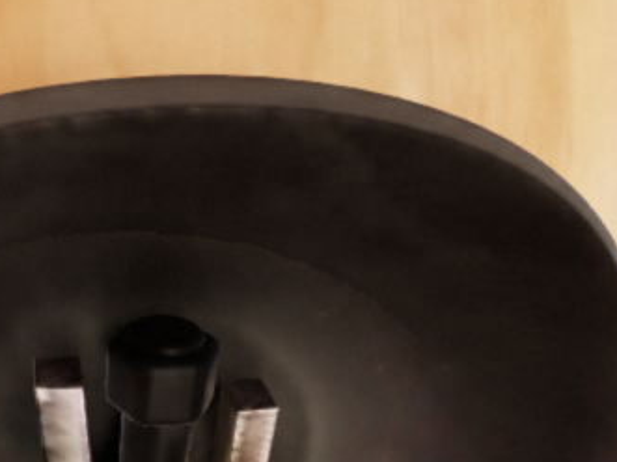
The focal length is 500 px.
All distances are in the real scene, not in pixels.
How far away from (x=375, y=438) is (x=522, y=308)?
0.060 meters

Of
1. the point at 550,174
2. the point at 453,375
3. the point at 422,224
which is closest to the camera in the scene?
the point at 550,174

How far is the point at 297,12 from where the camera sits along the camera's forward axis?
0.316 ft

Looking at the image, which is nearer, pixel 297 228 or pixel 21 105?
pixel 21 105

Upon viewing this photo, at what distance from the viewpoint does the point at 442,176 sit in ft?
0.163

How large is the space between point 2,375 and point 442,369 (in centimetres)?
9.2

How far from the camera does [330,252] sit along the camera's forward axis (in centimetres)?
8.9

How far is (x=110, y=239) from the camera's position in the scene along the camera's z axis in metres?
0.078

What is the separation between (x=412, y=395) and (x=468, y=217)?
0.065 metres

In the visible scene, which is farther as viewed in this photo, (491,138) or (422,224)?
(422,224)

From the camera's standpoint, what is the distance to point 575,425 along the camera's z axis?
8.5 cm

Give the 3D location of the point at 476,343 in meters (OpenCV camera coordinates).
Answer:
(0.035, 0.022, 0.096)

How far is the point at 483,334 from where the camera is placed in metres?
0.092

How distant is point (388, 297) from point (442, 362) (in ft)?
0.072

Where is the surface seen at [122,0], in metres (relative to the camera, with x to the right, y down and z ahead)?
(-0.033, -0.043, 0.080)

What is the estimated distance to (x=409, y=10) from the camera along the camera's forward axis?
0.357ft

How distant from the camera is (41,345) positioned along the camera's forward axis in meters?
0.085
